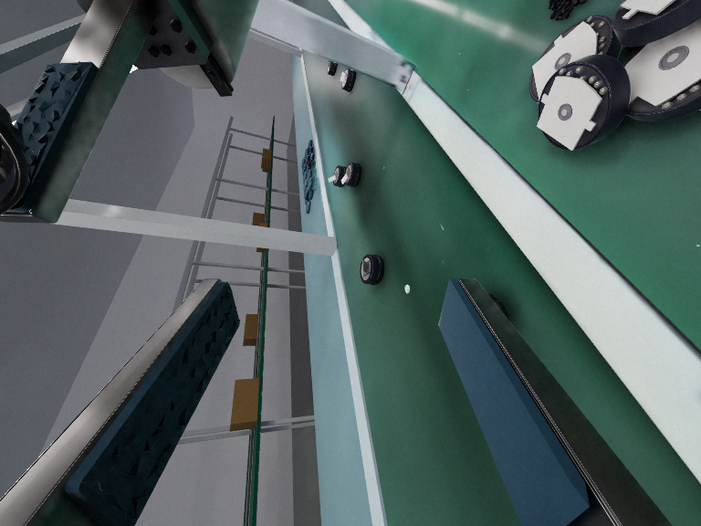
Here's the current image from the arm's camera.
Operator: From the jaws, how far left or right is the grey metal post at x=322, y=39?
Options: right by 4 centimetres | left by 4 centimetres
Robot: left by 4 centimetres
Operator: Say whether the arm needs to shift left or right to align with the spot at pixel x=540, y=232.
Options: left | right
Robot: right
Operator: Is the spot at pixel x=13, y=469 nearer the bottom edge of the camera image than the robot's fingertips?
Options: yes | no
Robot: yes
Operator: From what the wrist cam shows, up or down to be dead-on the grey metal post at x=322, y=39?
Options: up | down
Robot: up
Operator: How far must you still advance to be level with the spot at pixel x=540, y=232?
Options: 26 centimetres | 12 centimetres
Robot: 12 centimetres
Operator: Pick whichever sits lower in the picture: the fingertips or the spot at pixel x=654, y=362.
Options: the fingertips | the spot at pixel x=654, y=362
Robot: the spot at pixel x=654, y=362
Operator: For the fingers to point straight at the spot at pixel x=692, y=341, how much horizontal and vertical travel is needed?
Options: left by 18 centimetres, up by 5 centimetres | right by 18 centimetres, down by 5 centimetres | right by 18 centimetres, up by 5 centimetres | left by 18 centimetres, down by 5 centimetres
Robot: right by 18 centimetres, down by 5 centimetres
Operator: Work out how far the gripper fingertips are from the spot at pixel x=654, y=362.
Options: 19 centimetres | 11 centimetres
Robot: 19 centimetres
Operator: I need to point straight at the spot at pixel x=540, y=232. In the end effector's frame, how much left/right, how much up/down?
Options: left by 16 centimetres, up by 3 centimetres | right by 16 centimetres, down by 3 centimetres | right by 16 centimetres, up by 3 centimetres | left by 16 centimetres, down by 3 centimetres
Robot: right by 16 centimetres, down by 3 centimetres
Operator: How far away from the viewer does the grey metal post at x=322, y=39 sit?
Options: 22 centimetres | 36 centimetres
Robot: 36 centimetres
